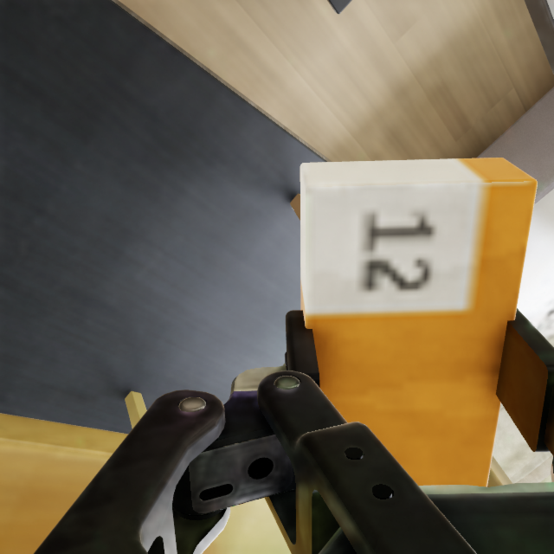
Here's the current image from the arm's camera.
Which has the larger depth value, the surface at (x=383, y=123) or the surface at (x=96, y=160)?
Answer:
the surface at (x=383, y=123)
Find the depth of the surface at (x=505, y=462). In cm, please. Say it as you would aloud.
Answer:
one hundred forty-nine centimetres
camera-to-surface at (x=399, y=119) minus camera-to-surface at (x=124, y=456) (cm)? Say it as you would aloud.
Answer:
one hundred twenty-seven centimetres
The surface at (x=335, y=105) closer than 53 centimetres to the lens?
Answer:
no
